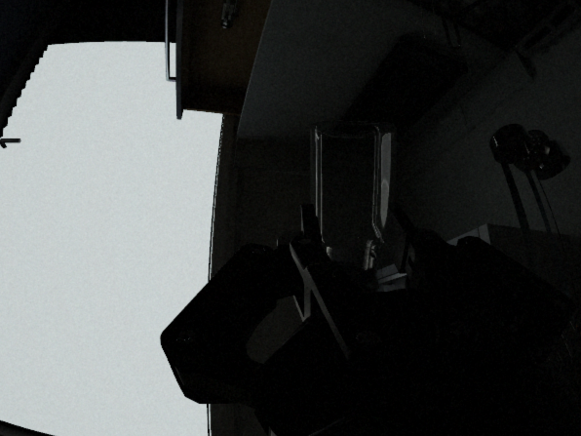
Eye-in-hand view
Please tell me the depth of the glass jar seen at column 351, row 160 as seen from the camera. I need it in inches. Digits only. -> 5.5
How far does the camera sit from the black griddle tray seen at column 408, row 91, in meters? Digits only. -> 0.799
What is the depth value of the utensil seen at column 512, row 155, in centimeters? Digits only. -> 39.6
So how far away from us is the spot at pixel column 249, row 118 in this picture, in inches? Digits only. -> 38.1
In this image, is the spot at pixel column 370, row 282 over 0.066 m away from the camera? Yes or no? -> Yes.
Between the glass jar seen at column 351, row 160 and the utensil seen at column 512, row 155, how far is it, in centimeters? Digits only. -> 40.8
